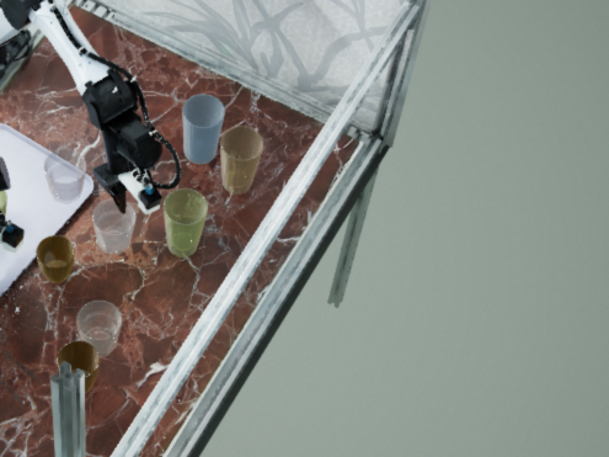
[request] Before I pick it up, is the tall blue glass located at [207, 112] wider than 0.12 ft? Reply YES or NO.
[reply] YES
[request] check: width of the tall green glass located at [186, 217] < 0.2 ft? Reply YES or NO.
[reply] NO
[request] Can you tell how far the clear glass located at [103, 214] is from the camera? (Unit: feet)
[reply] The clear glass located at [103, 214] sits about 9.5 ft away.
